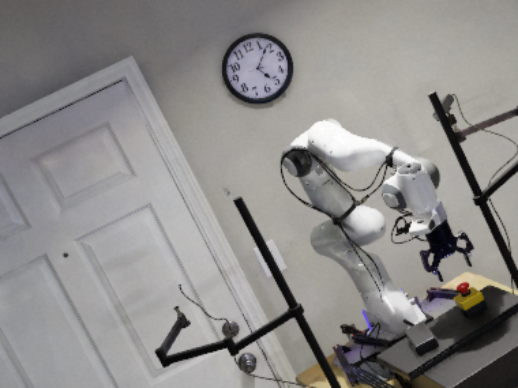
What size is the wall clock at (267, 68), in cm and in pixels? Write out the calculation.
Physical size ≈ 24.5 cm
Endpoints: (222, 68), (293, 68)
Apparent size = 293 − 222 = 71 px
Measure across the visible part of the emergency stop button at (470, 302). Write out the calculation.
Physical size ≈ 9.9 cm
Endpoints: (461, 283), (476, 314)
Apparent size = √((476 − 461)² + (314 − 283)²) = 34 px
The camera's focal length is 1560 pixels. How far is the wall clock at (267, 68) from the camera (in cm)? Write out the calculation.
Distance = focal length × physical size ÷ apparent size = 1560 × 24.5 ÷ 71 = 538.3 cm
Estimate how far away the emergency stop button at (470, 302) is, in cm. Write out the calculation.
Distance = focal length × physical size ÷ apparent size = 1560 × 9.9 ÷ 34 = 454.2 cm
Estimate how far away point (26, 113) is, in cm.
530.0
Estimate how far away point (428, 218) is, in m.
4.32
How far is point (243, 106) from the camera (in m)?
5.47
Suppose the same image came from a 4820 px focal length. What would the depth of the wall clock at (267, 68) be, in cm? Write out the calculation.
Distance = focal length × physical size ÷ apparent size = 4820 × 24.5 ÷ 71 = 1663.2 cm
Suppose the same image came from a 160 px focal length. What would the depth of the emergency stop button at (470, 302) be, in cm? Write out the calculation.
Distance = focal length × physical size ÷ apparent size = 160 × 9.9 ÷ 34 = 46.6 cm
